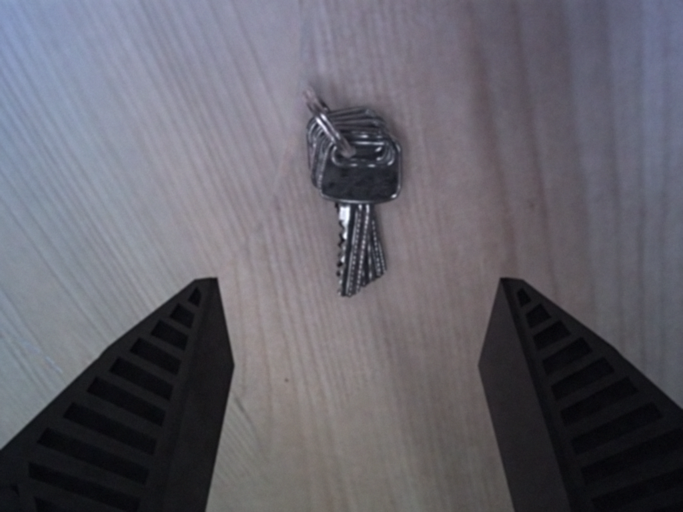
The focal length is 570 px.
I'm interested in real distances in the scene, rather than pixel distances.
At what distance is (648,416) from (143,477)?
0.249ft

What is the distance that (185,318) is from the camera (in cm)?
10.3

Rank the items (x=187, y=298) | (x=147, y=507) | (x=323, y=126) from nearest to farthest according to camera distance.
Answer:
1. (x=147, y=507)
2. (x=187, y=298)
3. (x=323, y=126)

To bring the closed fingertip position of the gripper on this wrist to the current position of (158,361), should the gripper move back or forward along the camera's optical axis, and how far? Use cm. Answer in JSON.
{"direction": "back", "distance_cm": 2.5}

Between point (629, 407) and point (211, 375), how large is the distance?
70mm

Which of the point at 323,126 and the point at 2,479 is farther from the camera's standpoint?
the point at 323,126

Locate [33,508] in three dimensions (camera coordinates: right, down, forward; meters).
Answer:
(-0.041, 0.034, 0.077)

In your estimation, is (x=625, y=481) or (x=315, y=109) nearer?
(x=625, y=481)

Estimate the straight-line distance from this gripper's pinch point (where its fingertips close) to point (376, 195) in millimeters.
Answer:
45

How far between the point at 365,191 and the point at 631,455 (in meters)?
0.09

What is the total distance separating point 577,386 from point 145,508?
0.07 meters

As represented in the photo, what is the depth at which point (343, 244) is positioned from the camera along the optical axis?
6.46 inches

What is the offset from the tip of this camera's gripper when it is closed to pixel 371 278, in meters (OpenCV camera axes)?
(0.006, -0.005, 0.053)

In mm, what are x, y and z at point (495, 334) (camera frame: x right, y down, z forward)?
(30, 15, 112)

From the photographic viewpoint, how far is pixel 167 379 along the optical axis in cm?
9.2

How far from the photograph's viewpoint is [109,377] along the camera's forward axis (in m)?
0.09

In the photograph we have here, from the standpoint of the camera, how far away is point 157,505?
77 millimetres

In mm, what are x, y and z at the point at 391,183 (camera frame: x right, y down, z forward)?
(13, -19, 153)

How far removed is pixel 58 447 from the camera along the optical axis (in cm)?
8.4

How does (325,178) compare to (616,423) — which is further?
(325,178)

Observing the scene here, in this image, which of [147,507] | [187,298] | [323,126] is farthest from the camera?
[323,126]

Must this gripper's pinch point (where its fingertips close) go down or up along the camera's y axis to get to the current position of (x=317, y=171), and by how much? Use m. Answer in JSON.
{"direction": "up", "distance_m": 0.034}

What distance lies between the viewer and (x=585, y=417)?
3.41 inches

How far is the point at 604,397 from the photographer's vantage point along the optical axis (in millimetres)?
91

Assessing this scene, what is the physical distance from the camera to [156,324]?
0.10 m

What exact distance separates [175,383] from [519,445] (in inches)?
2.31
